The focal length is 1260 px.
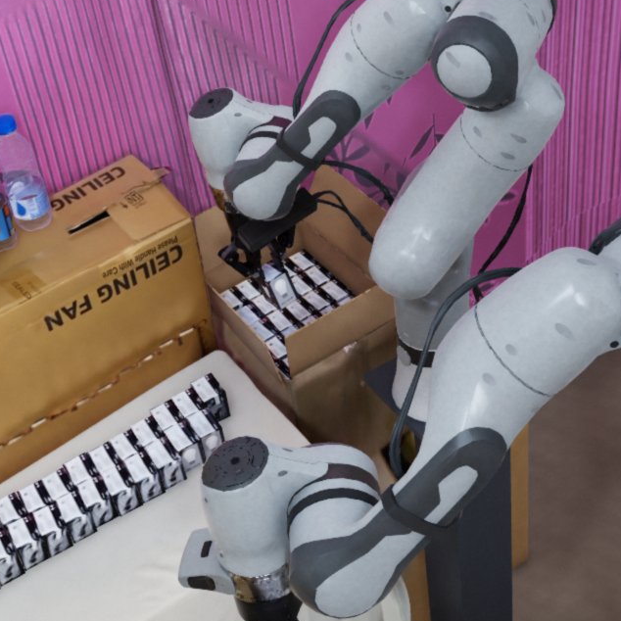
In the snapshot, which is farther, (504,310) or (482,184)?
(482,184)

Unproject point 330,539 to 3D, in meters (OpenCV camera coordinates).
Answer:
(0.019, 0.213, 1.172)

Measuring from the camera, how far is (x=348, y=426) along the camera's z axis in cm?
219.7

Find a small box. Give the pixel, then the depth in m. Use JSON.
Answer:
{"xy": [25, 534], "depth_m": 1.791}

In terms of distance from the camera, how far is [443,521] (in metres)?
1.152

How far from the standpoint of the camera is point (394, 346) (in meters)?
2.150

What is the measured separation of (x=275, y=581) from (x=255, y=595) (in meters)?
0.028

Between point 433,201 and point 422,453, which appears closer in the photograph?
point 422,453

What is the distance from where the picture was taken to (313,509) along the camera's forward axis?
1.209 m

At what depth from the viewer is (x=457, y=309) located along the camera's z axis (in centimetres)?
180.0

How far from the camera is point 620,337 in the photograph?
1132mm

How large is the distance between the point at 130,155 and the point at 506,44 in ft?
2.601

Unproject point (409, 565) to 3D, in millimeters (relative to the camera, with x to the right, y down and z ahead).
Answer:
(204, 524, 2577)

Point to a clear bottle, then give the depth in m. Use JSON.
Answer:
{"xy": [31, 214], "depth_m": 1.892}

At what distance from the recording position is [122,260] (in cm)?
187.7

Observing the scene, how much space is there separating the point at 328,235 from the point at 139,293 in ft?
1.544

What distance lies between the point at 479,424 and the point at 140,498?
858 mm

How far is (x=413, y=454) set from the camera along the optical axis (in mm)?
2366
